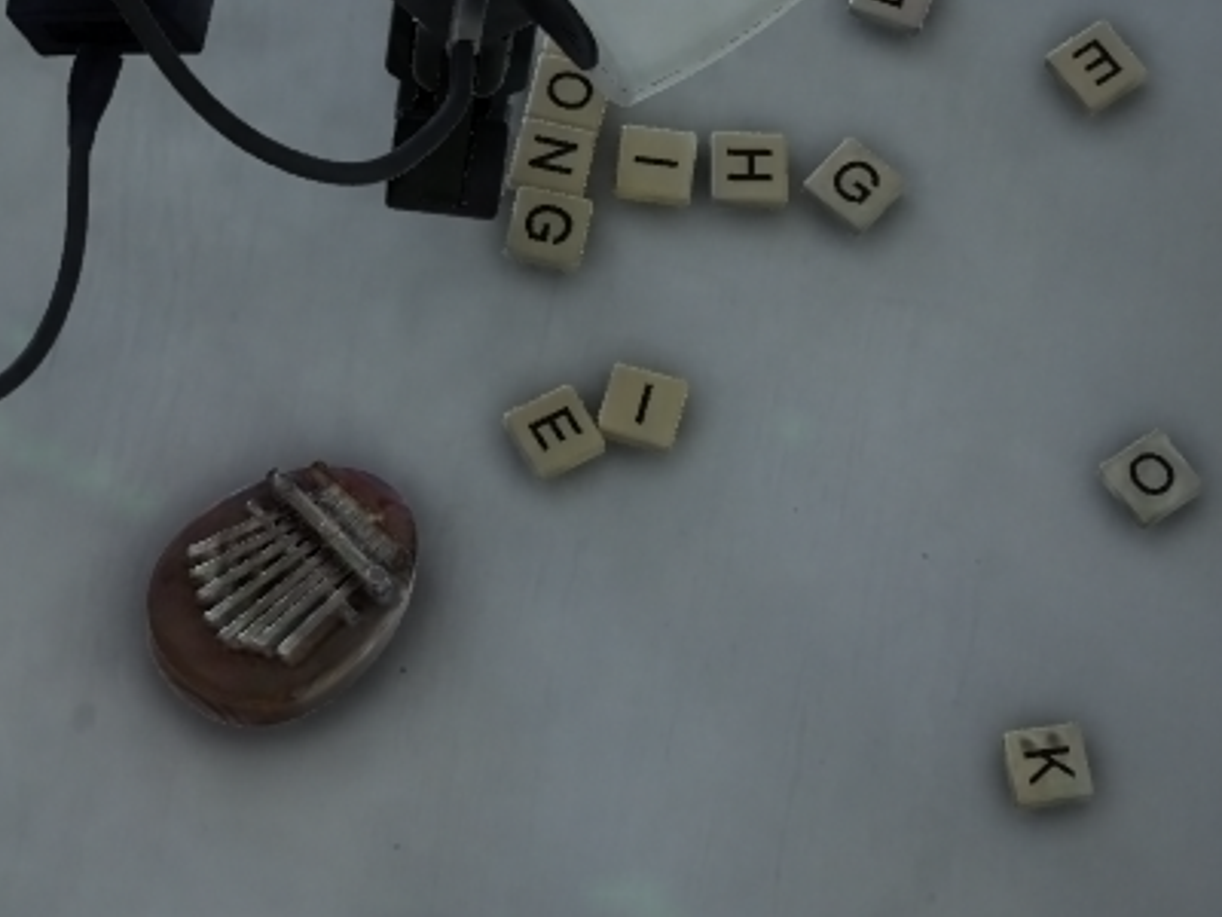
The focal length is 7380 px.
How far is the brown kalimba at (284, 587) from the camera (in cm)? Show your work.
Actual size ≈ 7.4 cm
Opposite edges: (177, 695), (389, 483)
Size in the image = sqrt((389 - 177)^2 + (695 - 483)^2) = 300 px
Depth = focal length * actual size / size in the image = 7380 * 7.4 / 300 = 182.0 cm
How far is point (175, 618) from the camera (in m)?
1.784
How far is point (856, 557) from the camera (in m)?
1.817
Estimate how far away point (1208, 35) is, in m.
1.881
